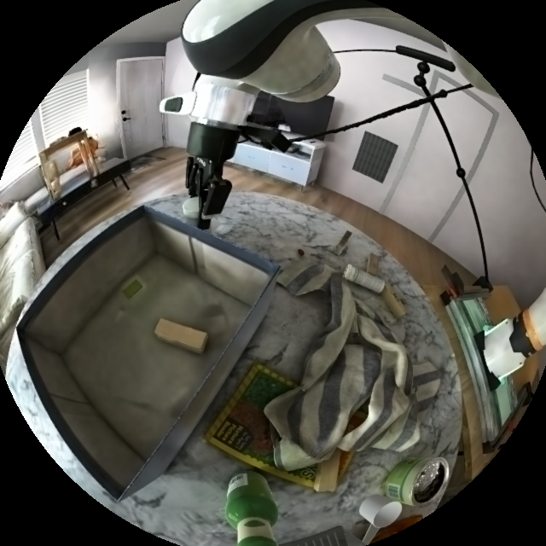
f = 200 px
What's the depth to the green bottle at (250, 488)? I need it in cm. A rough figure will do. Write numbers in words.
Eleven centimetres.
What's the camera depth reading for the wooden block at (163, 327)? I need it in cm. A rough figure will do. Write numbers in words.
Twenty-four centimetres.
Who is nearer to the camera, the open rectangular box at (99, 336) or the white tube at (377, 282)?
The open rectangular box.
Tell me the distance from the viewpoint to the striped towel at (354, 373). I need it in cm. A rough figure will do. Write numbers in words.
Twenty-three centimetres.
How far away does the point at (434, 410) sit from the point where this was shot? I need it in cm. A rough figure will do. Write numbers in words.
Twenty-two centimetres.
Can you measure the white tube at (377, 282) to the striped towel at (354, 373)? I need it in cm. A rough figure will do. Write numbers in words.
Twenty-one centimetres.
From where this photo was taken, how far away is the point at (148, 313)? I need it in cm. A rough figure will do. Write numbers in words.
Twenty-eight centimetres.
